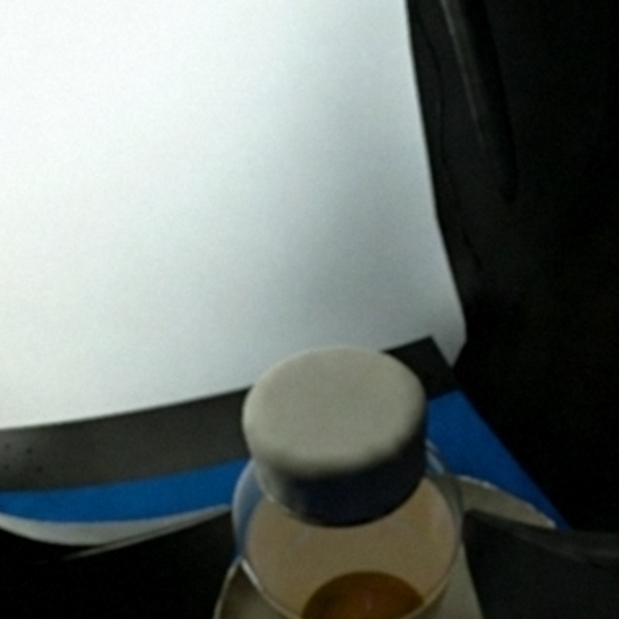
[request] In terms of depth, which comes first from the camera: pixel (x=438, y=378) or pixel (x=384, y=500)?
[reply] pixel (x=384, y=500)
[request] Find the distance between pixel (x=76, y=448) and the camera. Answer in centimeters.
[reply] 31.9
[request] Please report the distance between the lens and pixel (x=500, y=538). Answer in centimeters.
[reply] 7.6
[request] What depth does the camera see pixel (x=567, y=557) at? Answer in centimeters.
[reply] 4.9
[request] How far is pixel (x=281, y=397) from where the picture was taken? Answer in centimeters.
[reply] 9.1
